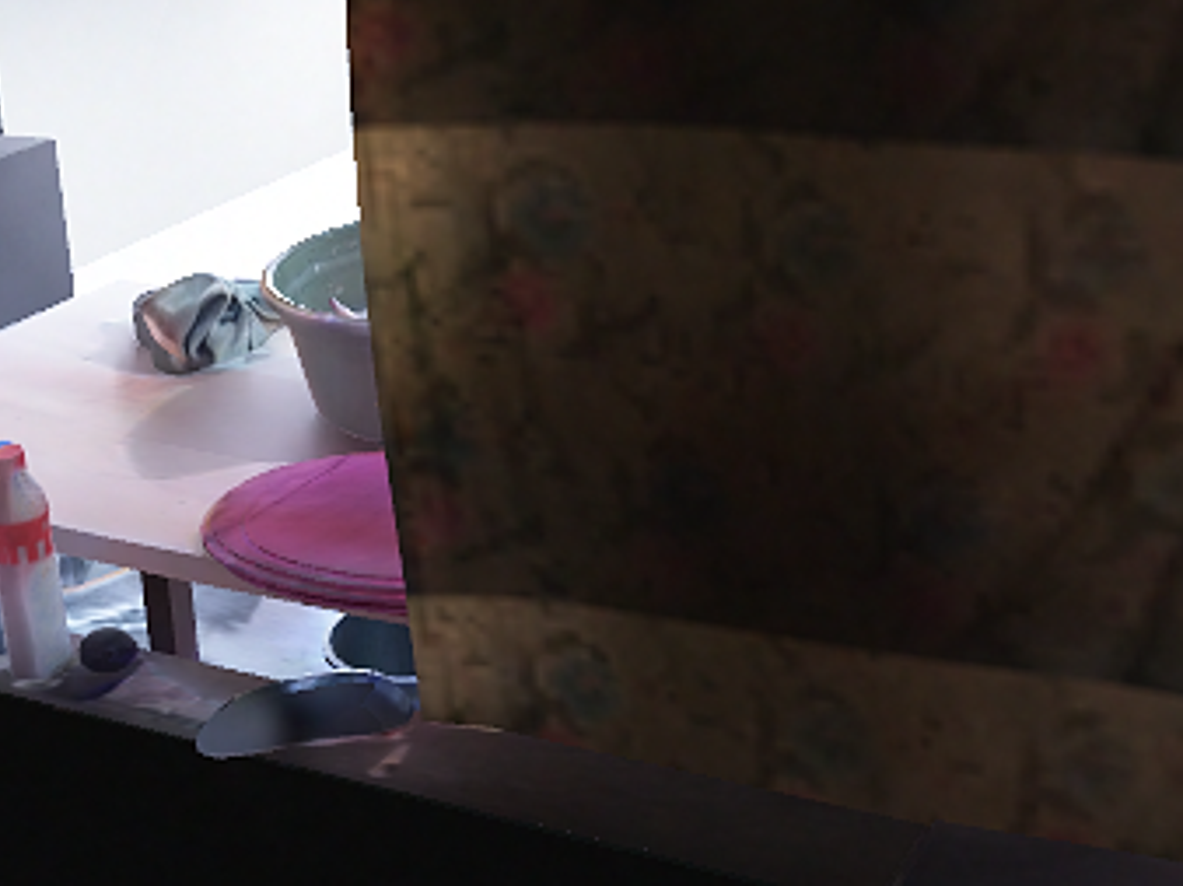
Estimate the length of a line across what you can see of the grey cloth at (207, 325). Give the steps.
Physical size ≈ 12.0 cm
Opposite edges: (189, 274), (220, 361)
Size in the image = √((220 − 189)² + (361 − 274)²) = 92 px
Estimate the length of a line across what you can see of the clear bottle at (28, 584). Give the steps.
Physical size ≈ 20.3 cm
Opposite edges: (13, 483), (43, 678)
Size in the image = √((43 − 13)² + (678 − 483)²) = 197 px
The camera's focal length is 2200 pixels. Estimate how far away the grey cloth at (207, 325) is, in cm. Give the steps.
Distance = focal length × physical size ÷ size in the image = 2200 × 12.0 ÷ 92 = 287.0 cm
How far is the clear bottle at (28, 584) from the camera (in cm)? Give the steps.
Distance = focal length × physical size ÷ size in the image = 2200 × 20.3 ÷ 197 = 226.7 cm
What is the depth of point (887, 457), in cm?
179.2
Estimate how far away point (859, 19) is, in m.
1.685
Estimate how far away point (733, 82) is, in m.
1.759
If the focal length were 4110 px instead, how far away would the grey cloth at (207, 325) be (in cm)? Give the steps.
Distance = focal length × physical size ÷ size in the image = 4110 × 12.0 ÷ 92 = 536.1 cm
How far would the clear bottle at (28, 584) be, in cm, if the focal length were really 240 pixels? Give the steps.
Distance = focal length × physical size ÷ size in the image = 240 × 20.3 ÷ 197 = 24.7 cm
